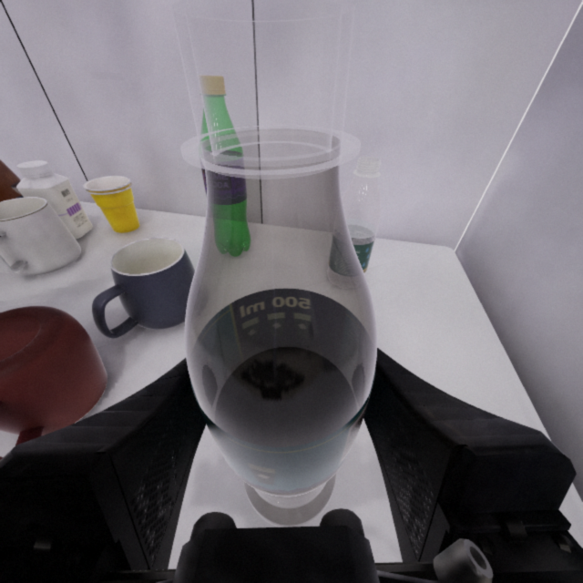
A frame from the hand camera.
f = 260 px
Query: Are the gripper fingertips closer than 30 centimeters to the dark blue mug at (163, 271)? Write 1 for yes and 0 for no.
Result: 1
